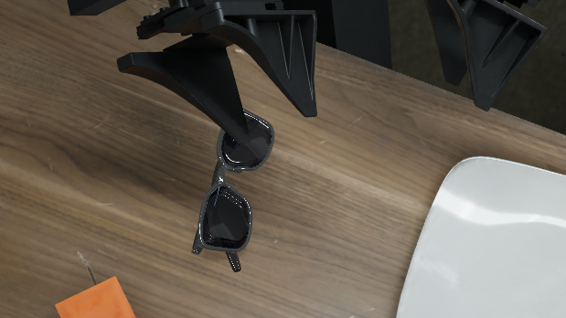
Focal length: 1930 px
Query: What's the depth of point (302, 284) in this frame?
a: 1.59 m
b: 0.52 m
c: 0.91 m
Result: a
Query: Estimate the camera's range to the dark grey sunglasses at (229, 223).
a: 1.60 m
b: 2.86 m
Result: a
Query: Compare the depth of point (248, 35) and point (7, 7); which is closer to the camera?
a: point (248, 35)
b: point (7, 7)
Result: a
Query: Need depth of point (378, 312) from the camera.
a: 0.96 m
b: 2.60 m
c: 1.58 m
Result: c
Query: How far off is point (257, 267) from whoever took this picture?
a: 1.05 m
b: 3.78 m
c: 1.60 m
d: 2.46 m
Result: c
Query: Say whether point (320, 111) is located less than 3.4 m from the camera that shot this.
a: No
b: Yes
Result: b
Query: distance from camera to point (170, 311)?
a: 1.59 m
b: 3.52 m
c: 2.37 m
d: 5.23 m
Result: a
